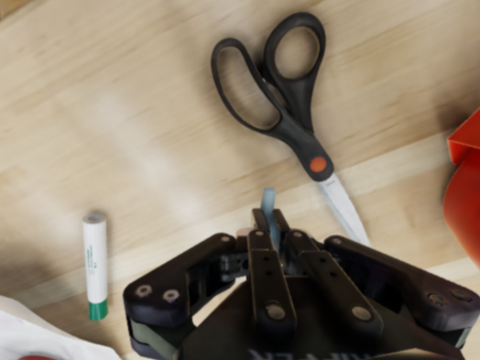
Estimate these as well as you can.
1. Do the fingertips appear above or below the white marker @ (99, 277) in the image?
Above.
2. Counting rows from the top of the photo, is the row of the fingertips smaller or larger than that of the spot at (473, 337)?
Smaller.
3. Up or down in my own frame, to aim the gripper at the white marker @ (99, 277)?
Down.
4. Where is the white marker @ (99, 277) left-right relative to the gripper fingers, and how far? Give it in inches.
Left: 5.6in.
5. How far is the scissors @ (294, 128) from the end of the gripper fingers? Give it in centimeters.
6.5cm.
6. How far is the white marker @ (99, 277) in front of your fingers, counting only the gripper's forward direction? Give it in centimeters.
2.5cm.
